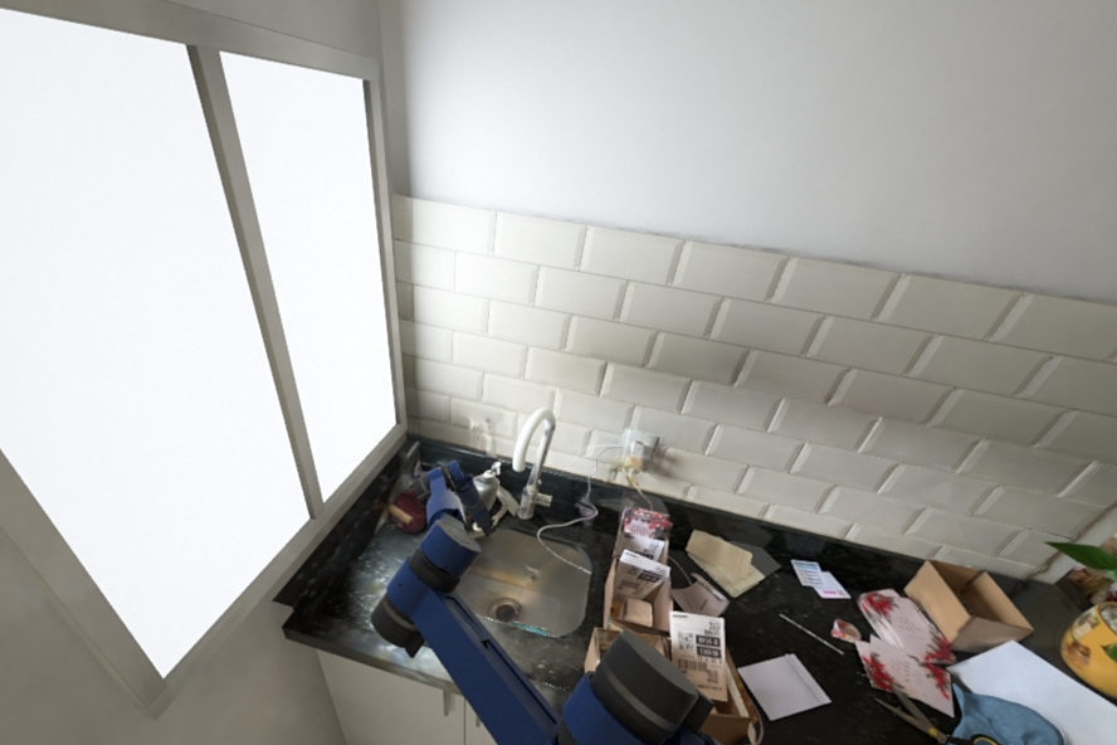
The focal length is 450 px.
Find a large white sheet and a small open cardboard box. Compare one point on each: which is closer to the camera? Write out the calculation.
Large white sheet: pixel (1082, 714), depth ≈ 84.1 cm
Small open cardboard box: pixel (936, 597), depth ≈ 107.3 cm
Comparison: 84.1 < 107.3
Answer: large white sheet
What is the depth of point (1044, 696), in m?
0.890
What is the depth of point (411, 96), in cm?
95.2
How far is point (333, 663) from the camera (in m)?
1.131
